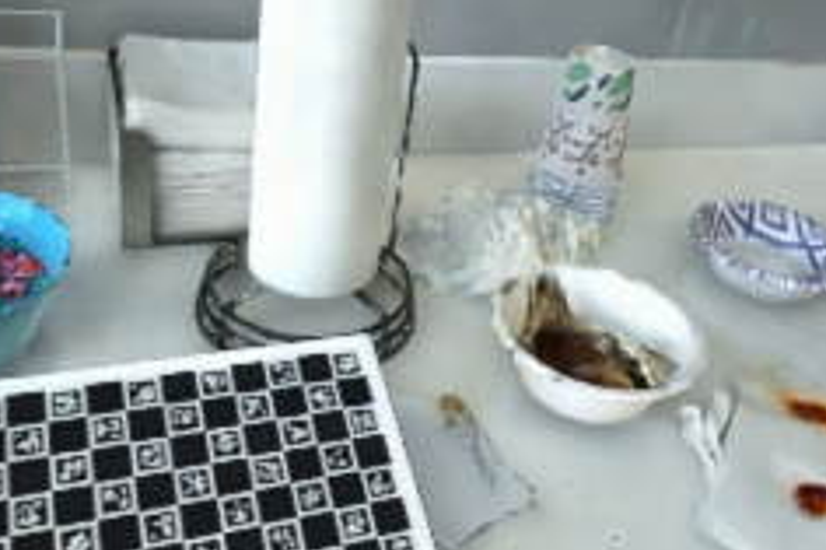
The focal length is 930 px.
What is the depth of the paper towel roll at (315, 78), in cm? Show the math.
Physical size: about 9.2 cm
Edge pixels: (259, 71), (401, 90)
Size in the image = sqrt((401 - 259)^2 + (90 - 71)^2) = 143 px
Depth = focal length * physical size / size in the image = 930 * 9.2 / 143 = 59.8 cm
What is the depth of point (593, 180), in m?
0.871
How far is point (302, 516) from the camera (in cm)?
50.6
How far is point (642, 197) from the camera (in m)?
0.981
